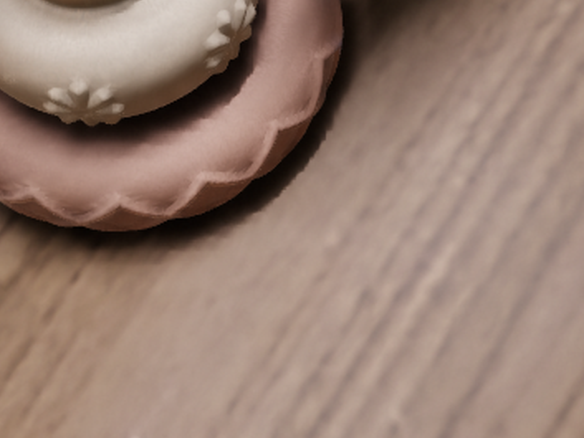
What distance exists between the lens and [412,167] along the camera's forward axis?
0.807 feet

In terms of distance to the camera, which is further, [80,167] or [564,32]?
[564,32]

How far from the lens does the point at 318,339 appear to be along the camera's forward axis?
23.6 cm

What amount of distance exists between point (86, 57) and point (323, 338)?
5.9 centimetres

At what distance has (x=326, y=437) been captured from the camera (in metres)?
0.229

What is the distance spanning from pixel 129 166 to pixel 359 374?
0.163 feet

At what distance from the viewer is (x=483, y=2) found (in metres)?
0.257

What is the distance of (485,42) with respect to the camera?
25.4 cm

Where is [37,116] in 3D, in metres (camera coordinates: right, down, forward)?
(-0.042, -0.017, 0.236)

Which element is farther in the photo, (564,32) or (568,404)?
(564,32)

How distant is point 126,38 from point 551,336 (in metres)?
0.082

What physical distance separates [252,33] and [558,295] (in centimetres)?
6.5

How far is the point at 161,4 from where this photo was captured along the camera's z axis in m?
0.221

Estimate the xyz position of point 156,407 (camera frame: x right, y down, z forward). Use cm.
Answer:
(-2.2, 3.0, 23.3)

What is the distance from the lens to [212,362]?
235mm

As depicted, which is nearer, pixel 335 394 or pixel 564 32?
pixel 335 394

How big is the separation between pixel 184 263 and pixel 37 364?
3.0cm

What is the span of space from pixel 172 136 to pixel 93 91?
0.017 metres

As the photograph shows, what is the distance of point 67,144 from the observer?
0.234 metres

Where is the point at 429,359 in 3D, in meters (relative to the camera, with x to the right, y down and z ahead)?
(0.022, 0.022, 0.233)

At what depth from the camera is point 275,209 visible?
24.5 cm
